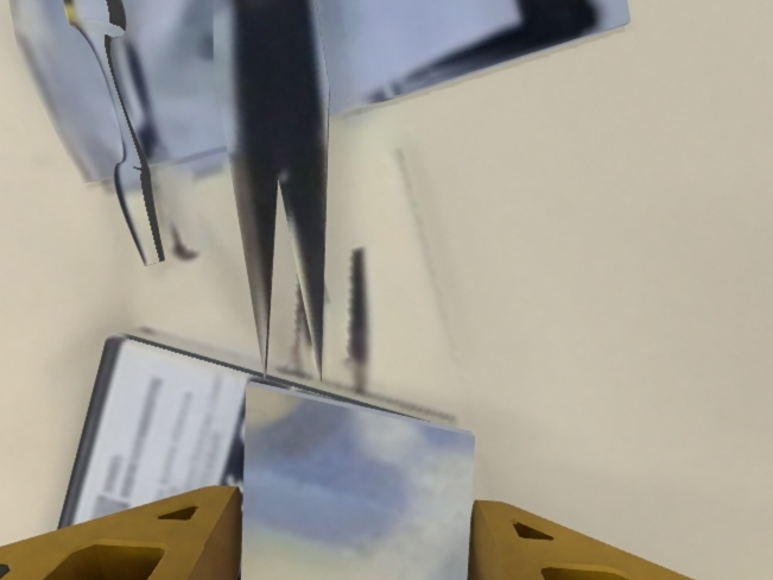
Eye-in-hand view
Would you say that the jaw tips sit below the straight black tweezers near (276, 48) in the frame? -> Yes.
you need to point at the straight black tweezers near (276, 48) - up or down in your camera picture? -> Up.
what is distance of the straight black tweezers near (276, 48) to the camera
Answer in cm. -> About 10.4 centimetres.
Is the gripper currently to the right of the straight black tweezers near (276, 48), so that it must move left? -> Yes.
